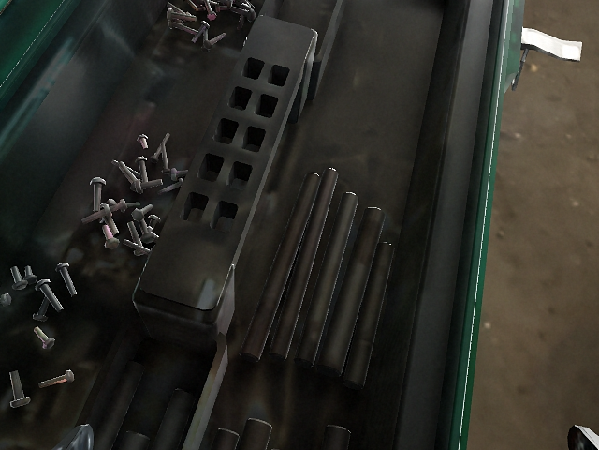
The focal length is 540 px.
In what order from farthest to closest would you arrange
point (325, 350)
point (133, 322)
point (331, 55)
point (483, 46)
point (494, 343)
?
point (494, 343)
point (331, 55)
point (483, 46)
point (325, 350)
point (133, 322)

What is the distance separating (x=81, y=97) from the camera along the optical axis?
0.901 feet

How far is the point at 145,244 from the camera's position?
26.2cm

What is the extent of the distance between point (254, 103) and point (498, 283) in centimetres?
23.7

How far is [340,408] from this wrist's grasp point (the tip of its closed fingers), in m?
0.119

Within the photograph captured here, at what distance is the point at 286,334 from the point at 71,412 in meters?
0.094

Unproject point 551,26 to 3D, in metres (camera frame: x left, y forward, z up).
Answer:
(-0.236, 0.508, 0.185)

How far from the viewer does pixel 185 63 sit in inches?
12.59

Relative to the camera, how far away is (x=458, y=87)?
10.91 inches

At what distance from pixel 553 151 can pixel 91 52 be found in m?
0.357

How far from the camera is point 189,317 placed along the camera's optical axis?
198mm

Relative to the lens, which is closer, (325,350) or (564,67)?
(325,350)

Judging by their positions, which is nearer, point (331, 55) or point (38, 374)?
point (38, 374)

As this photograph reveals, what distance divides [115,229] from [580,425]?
0.997ft

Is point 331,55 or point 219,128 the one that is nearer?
point 219,128

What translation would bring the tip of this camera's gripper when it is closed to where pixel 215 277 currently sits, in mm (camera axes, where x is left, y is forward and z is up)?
(38, 77, 20)

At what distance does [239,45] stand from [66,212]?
0.473 feet

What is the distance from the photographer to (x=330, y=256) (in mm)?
258

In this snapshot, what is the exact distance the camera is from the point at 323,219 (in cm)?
26.9

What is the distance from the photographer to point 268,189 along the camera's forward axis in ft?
0.932

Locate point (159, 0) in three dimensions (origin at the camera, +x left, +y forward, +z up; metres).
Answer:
(0.086, 0.332, 0.137)

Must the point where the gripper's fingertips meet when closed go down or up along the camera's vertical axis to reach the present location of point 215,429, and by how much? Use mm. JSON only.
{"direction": "down", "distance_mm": 46}

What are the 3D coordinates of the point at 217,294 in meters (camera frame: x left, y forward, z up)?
(0.030, 0.200, -0.026)

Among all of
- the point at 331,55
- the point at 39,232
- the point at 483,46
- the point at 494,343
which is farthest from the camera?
the point at 494,343

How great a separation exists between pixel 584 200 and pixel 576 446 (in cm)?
35.6

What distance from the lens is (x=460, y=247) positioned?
239mm

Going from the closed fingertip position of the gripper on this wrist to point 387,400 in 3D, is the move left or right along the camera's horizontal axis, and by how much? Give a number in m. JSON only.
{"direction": "right", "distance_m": 0.028}
